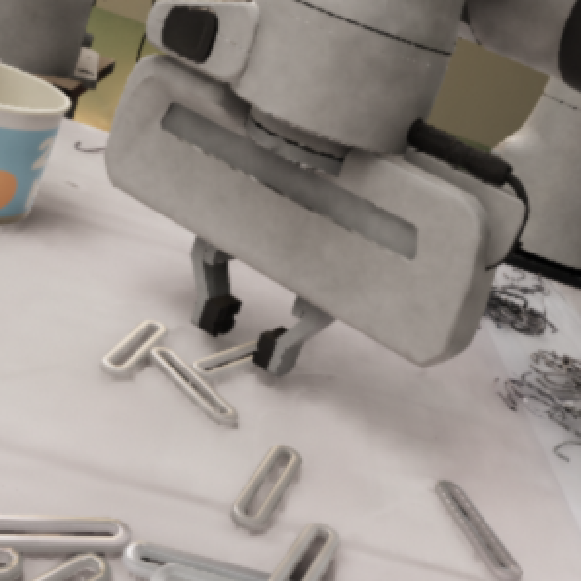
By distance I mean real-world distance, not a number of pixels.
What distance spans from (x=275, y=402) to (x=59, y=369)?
0.322 feet

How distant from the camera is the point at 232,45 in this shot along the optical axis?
358 millimetres

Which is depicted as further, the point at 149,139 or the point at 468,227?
the point at 149,139

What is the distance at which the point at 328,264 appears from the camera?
37.3cm

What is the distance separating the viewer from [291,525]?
1.068 ft

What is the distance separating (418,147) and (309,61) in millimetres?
59

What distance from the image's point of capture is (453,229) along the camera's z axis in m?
0.340

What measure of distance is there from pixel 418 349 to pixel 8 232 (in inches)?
9.65

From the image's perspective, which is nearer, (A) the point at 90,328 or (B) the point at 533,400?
(A) the point at 90,328

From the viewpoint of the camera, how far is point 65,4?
76.9 cm

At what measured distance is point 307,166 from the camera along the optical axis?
36.1cm

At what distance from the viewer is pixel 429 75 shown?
13.66 inches

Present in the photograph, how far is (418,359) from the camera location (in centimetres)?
35.8

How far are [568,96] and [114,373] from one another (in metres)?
0.578

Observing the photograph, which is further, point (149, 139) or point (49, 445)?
point (149, 139)

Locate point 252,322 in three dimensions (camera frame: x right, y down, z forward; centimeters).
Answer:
(-2.1, 1.7, 47.7)

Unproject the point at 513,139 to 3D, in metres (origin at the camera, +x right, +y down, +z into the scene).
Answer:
(0.224, -0.152, 0.851)
